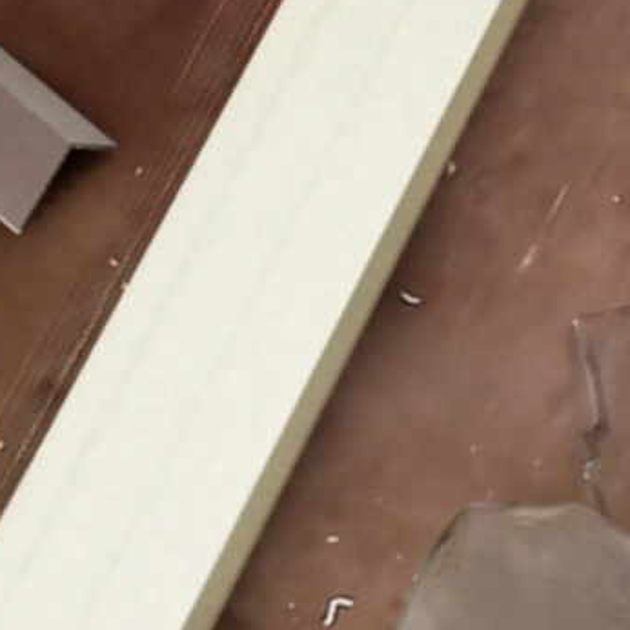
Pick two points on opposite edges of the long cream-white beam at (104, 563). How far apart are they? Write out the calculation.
Real size ~ 7.1 cm
Edges: (3, 512), (216, 621)
Size in pixels = sqrt((216 - 3)**2 + (621 - 512)**2) = 239 px
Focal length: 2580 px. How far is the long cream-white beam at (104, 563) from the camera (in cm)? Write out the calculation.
Depth = focal length * real size / size in pixels = 2580 * 7.1 / 239 = 76.6 cm
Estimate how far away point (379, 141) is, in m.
0.81
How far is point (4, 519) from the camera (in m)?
0.76
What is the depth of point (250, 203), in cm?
79.9
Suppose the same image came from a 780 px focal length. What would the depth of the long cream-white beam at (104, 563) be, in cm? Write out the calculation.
Depth = focal length * real size / size in pixels = 780 * 7.1 / 239 = 23.2 cm
